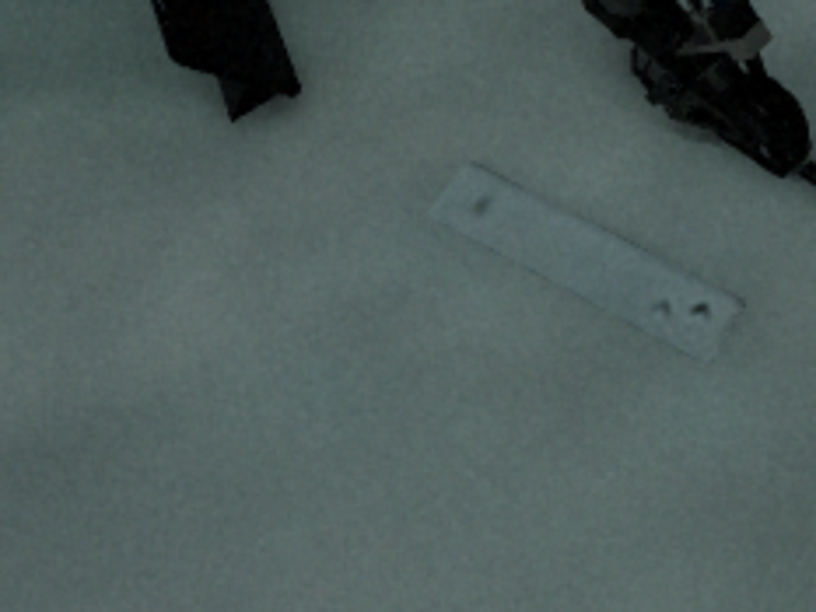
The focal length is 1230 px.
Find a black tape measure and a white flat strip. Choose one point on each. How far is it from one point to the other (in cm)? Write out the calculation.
Black tape measure: pixel (747, 99), depth: about 110.0 cm
White flat strip: pixel (604, 260), depth: about 110.4 cm
Gap across the image: about 19.3 cm
Depth gap = 110.4 - 110.0 = 0.4 cm
Total distance = sqrt(gap across the image^2 + depth gap^2) = sqrt(19.3^2 + 0.4^2) = 19.3 cm
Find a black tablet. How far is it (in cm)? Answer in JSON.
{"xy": [187, 1], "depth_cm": 118.5}
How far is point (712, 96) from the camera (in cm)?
110.9
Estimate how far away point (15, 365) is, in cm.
107.0
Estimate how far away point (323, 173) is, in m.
1.17
